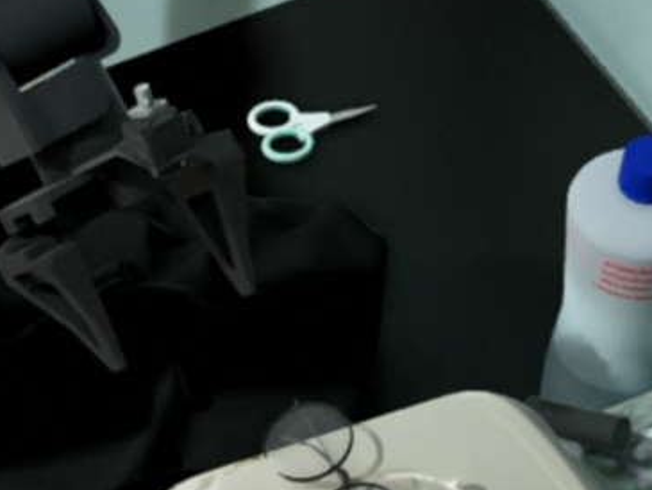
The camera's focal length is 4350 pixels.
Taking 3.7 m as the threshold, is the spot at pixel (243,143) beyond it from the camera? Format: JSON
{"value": false}
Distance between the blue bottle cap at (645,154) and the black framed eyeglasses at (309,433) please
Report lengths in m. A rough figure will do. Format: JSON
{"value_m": 0.3}
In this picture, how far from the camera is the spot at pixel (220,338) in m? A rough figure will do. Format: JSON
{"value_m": 2.6}
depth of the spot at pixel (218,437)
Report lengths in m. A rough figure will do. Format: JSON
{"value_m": 2.5}
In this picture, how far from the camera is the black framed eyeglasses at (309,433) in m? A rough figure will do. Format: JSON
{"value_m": 2.3}
